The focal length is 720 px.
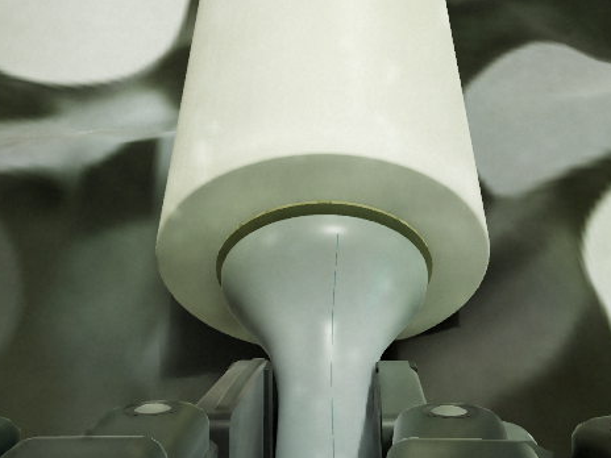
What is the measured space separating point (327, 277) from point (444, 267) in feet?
0.092

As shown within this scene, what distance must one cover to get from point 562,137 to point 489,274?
0.182 ft

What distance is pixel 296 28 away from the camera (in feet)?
0.437

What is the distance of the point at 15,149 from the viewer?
0.203m

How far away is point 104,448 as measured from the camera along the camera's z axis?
2.17 inches

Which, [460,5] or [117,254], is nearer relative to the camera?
[117,254]

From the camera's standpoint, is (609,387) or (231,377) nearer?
(231,377)

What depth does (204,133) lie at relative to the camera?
12.7 centimetres

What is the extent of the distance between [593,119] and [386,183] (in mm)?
98

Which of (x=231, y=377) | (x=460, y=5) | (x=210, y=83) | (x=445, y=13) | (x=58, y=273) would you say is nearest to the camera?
(x=231, y=377)

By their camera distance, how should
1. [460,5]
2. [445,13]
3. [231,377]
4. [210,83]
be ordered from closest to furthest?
[231,377] → [210,83] → [445,13] → [460,5]

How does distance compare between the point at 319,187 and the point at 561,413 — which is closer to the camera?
the point at 319,187

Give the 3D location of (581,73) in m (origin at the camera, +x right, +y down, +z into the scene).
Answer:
(0.086, -0.049, 0.221)

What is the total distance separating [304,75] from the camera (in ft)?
0.408

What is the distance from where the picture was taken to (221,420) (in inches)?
3.46

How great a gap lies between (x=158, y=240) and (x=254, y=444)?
0.042 metres

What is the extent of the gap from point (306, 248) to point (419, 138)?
26 millimetres

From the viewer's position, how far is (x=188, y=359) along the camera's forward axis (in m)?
0.173

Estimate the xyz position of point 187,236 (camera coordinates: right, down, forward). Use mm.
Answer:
(-20, 1, 128)

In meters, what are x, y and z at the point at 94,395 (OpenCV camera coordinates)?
(-0.049, 0.039, 0.171)

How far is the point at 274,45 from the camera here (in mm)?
132

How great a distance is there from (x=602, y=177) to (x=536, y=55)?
0.198 feet

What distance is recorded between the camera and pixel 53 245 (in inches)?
7.54
